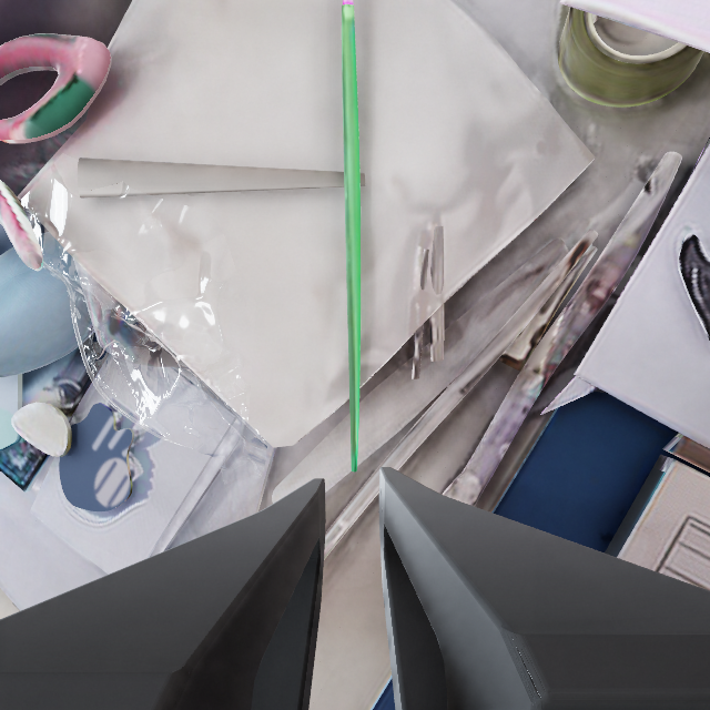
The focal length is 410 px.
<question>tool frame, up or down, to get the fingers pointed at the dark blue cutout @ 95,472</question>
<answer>down</answer>
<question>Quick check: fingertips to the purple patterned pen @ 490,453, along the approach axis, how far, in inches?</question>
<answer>1.2 in</answer>
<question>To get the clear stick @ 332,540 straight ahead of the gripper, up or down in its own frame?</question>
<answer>down</answer>
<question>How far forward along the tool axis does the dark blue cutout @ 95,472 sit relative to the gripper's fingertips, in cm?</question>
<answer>5.0 cm</answer>
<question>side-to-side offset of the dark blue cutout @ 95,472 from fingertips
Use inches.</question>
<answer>3.8 in left</answer>
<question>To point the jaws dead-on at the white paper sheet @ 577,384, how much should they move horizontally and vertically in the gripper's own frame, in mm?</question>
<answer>71 mm right, 17 mm up</answer>
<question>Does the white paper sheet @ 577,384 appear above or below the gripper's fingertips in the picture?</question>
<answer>above</answer>
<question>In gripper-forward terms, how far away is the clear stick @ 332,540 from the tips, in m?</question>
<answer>0.033 m</answer>
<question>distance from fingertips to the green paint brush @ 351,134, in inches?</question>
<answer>3.7 in</answer>
